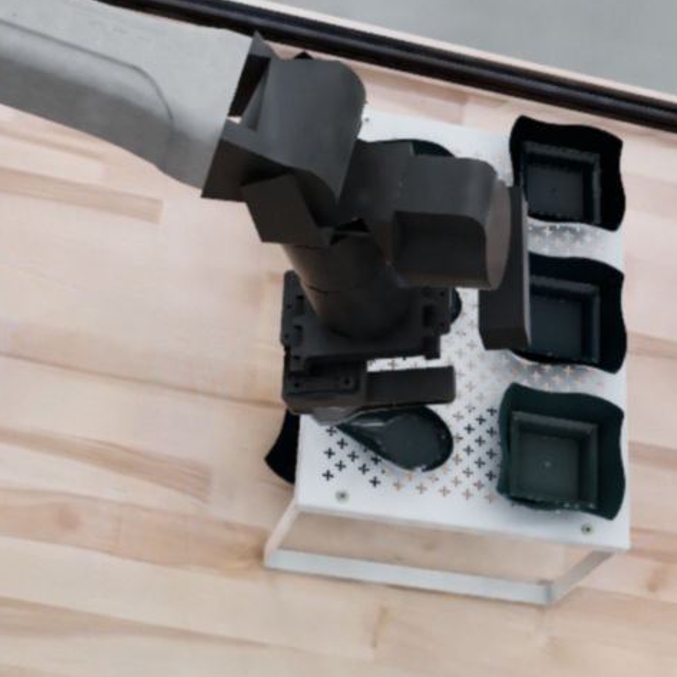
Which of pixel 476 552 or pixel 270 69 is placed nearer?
pixel 270 69

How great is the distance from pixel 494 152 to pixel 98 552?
41.9cm

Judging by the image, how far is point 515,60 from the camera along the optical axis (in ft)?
4.42

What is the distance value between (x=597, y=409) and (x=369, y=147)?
13.20 inches

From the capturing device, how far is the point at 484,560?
1.14 meters

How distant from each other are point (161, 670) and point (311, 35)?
566 millimetres

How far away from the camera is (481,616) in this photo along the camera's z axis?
1.12 meters

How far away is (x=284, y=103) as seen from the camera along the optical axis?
0.70 metres

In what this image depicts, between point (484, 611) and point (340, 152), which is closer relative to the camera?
point (340, 152)

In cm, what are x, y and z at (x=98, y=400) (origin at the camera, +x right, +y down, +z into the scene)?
(-18.4, 4.8, 112.4)

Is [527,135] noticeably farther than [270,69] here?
Yes

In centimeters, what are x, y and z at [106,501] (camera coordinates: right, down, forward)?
(-17.3, 12.1, 109.2)

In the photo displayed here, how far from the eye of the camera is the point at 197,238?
120.2cm

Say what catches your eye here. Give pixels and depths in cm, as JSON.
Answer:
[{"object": "black wavy square dish", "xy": [611, 144], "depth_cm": 109.9}]

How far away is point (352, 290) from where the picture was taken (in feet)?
2.60

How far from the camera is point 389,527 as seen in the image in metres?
1.13

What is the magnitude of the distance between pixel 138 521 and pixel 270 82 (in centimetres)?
48.0

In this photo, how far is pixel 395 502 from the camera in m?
0.97
